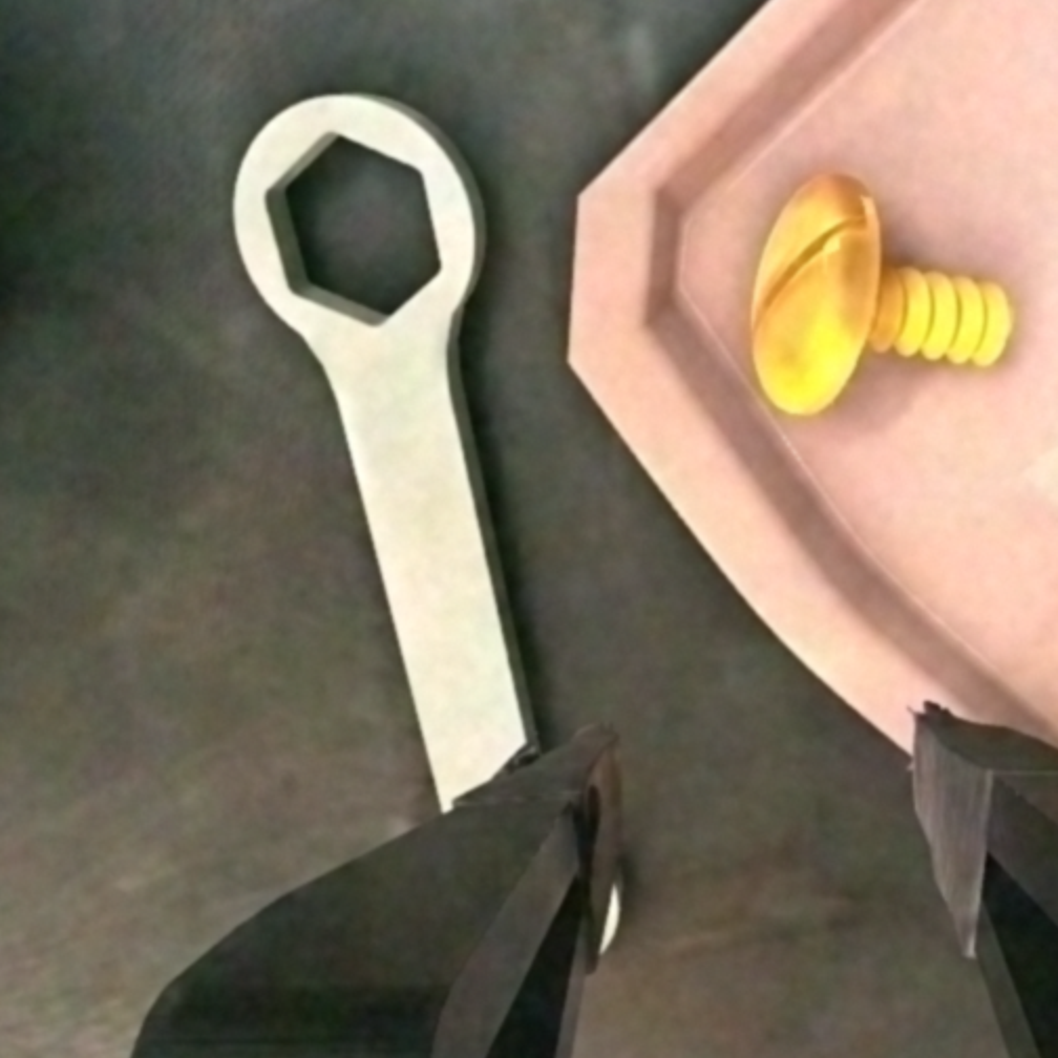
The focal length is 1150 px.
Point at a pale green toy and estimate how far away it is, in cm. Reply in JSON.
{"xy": [433, 588], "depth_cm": 20.0}
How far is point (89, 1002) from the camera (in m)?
0.27
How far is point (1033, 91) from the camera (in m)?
0.17
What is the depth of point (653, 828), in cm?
23.4
